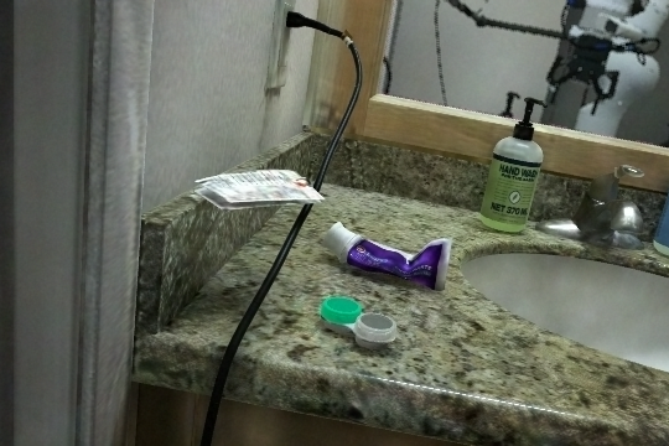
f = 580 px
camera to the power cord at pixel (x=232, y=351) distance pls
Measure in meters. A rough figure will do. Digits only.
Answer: 0.38
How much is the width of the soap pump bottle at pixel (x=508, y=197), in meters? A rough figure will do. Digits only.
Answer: 0.07
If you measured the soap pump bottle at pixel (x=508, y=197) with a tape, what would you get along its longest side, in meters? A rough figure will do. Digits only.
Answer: 0.13
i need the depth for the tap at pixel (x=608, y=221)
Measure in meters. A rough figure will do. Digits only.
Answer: 0.80
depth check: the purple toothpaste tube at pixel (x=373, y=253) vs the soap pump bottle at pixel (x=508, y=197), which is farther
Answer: soap pump bottle
